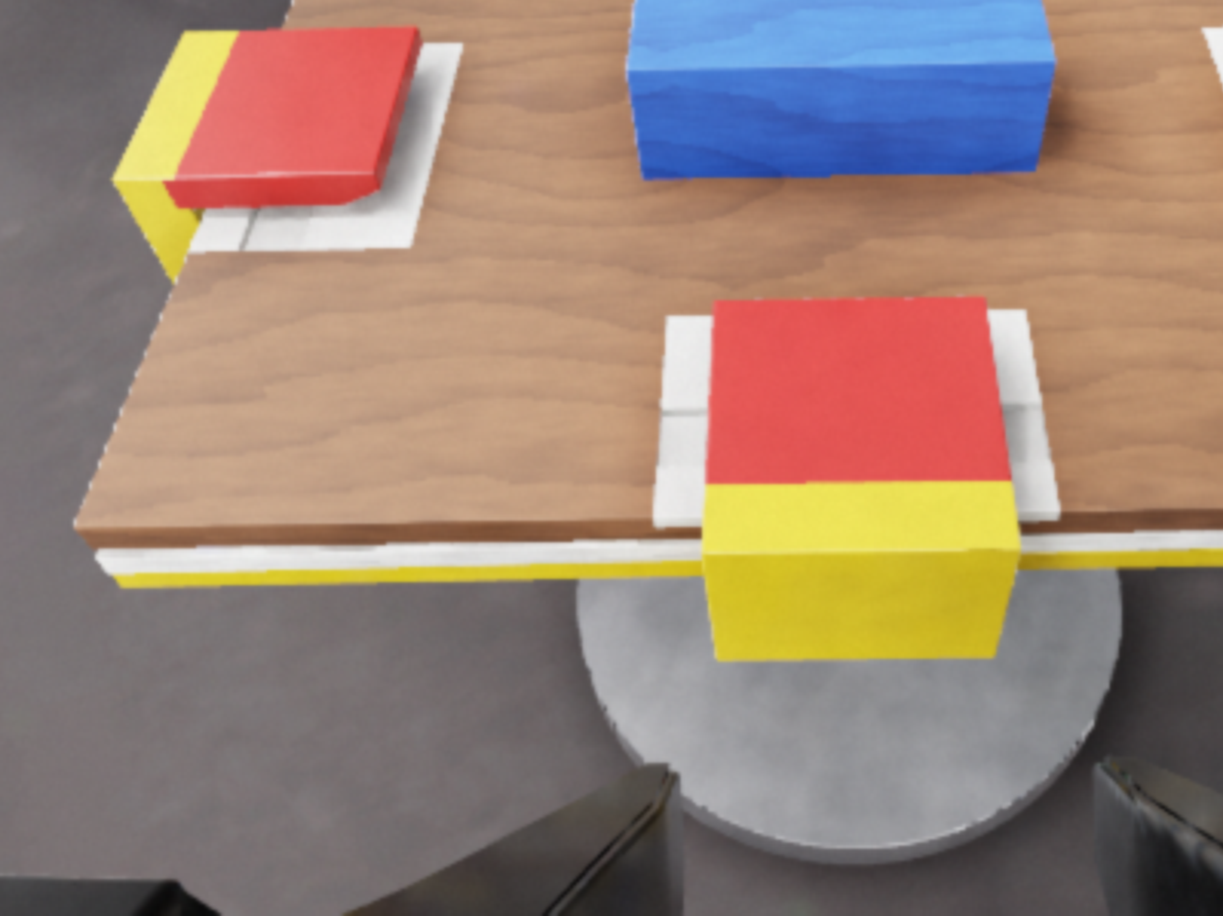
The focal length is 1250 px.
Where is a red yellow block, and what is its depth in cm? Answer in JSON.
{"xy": [881, 522], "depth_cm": 10.2}
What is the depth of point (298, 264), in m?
0.13
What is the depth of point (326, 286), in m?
0.13
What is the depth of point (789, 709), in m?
0.21
